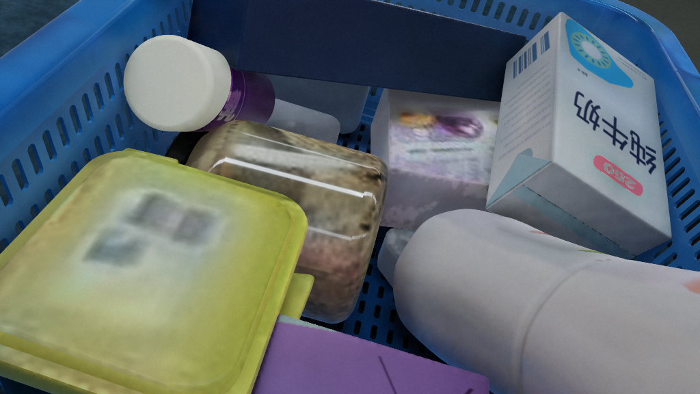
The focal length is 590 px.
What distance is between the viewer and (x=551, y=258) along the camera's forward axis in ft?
0.610

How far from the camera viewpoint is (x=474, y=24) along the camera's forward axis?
298mm

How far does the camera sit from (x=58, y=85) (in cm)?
18.3

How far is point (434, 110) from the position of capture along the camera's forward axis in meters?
0.312

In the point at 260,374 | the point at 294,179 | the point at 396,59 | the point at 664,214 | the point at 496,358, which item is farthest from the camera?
the point at 396,59

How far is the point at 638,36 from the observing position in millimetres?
340

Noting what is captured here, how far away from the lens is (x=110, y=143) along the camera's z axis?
1.062 feet

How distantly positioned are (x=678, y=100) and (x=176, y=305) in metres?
0.246

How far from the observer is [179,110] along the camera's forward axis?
21.7 centimetres

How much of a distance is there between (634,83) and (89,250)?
25.7 centimetres

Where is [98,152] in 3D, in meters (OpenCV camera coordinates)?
(-0.134, -0.024, 0.316)

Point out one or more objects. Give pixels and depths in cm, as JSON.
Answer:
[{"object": "milk carton", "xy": [592, 158], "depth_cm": 23.9}]

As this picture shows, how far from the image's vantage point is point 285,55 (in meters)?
0.242

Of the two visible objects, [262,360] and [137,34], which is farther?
[137,34]

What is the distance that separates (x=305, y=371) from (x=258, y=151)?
9.5 cm

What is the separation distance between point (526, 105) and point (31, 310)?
0.214 m

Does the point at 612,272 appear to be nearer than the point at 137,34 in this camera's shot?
Yes

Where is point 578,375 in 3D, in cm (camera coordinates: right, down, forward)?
(5.5, 4.3, 14.4)
